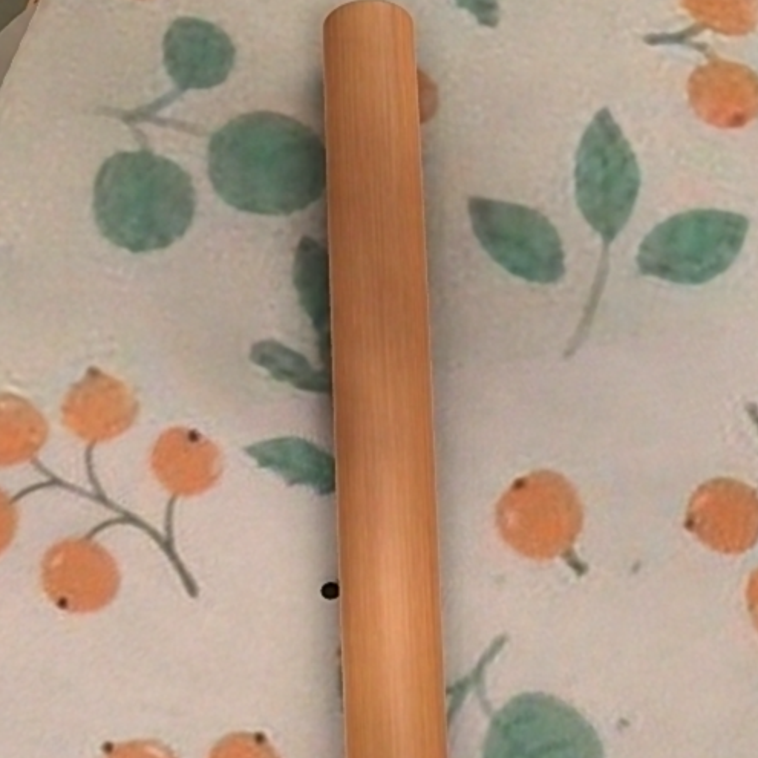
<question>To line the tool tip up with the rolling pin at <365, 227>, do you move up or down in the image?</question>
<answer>up</answer>
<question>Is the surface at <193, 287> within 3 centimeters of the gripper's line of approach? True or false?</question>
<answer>false</answer>
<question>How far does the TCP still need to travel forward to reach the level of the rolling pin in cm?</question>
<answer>~7.0 centimeters</answer>
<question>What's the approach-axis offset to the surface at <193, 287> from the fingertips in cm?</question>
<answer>~9.5 centimeters</answer>
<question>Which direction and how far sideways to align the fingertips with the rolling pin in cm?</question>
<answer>left: 0.5 centimeters</answer>
